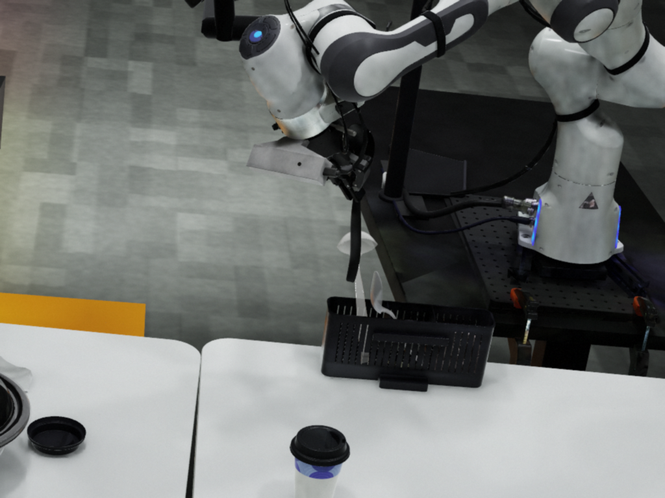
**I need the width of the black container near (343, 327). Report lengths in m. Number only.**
0.14

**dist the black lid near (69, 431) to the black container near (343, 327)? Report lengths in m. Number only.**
0.46

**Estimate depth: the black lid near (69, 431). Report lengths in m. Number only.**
2.52

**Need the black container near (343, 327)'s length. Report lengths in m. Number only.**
0.26

